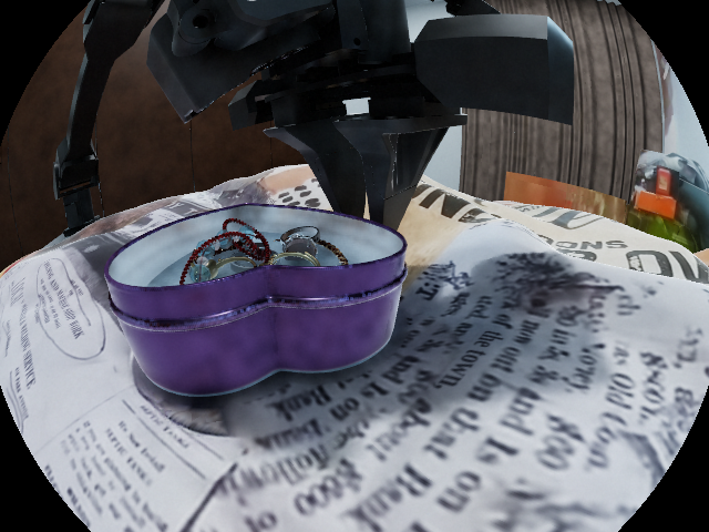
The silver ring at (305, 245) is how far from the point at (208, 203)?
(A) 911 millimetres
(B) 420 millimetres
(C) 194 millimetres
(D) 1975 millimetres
C
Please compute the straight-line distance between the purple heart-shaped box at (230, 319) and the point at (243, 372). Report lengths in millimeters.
19 millimetres.
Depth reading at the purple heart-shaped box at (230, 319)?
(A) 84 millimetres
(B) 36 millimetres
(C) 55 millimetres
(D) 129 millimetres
C
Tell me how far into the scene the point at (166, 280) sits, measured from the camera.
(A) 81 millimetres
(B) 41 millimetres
A
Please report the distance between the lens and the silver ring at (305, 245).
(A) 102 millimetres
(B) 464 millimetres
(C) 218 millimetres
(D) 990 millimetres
A
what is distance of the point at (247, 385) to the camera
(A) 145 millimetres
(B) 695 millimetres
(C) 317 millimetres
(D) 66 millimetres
D
